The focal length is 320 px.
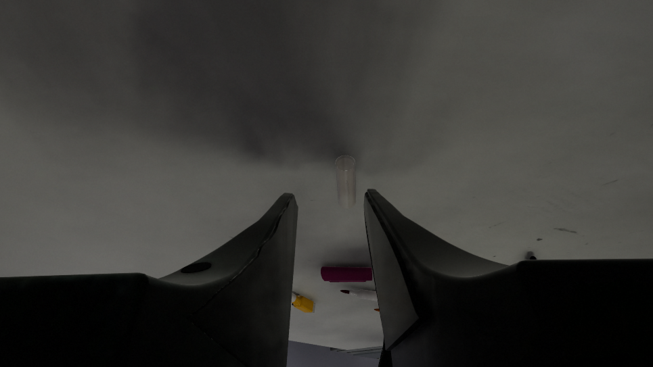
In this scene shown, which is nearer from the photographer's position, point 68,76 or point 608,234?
point 68,76

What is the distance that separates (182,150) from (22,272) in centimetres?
38.7

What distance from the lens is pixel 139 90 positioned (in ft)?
0.423

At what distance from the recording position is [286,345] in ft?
0.384

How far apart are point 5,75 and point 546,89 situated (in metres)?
0.203

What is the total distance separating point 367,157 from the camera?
0.496 feet

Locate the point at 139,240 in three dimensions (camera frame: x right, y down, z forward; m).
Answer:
(-0.154, 0.047, 0.268)

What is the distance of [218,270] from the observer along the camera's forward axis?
7.1cm

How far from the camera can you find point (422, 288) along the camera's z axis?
6.6 cm

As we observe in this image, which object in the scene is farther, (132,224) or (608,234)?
(132,224)

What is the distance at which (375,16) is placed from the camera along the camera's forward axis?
9.6cm

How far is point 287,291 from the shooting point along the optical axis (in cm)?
12.2

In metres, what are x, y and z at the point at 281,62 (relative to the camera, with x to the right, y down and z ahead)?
(-0.016, -0.042, 0.112)

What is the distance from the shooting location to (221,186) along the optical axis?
185 millimetres

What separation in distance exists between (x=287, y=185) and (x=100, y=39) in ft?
0.329

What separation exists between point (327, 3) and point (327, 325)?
0.495 metres

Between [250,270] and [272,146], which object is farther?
[272,146]
